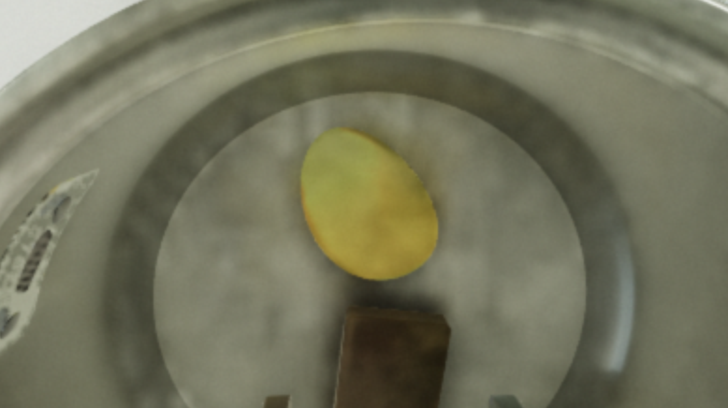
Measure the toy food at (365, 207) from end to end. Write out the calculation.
True size: about 5.0 cm
Edge pixels: (318, 135), (409, 273)
Size in pixels = sqrt((409 - 318)^2 + (273 - 135)^2) = 165 px
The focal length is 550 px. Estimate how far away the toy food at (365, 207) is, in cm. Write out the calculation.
Distance = focal length * true size / size in pixels = 550 * 5.0 / 165 = 16.7 cm
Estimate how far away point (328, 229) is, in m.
0.158
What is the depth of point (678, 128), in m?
0.095
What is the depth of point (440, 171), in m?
0.165
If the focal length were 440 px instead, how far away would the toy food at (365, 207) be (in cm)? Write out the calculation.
Distance = focal length * true size / size in pixels = 440 * 5.0 / 165 = 13.3 cm
